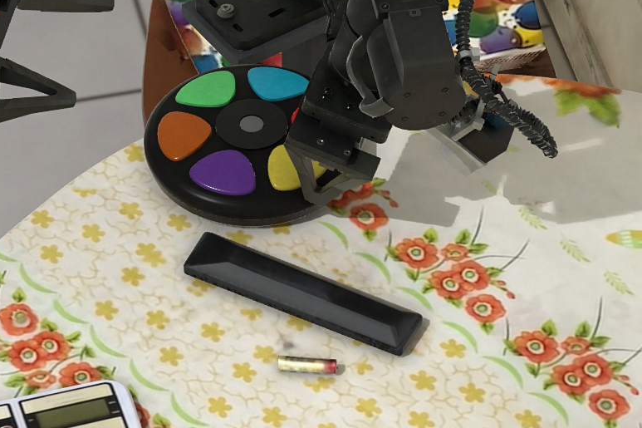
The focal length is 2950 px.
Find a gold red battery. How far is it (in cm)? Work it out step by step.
Location: (292, 363)
Opposite edges: (277, 362), (338, 366)
Span in pixels = sqrt((338 - 277)^2 + (366 - 362)^2) = 61 px
Physical span ≈ 4.2 cm
Depth = focal length * physical span / span in pixels = 2950 * 4.2 / 61 = 203.1 cm
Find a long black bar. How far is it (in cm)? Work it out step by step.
Location: (401, 327)
Opposite edges: (192, 251), (413, 336)
Span in pixels = sqrt((413 - 192)^2 + (336 - 251)^2) = 237 px
Physical span ≈ 17.7 cm
Depth = focal length * physical span / span in pixels = 2950 * 17.7 / 237 = 220.3 cm
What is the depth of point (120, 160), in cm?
222.6
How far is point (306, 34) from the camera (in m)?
2.327
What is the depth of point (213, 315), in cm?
211.2
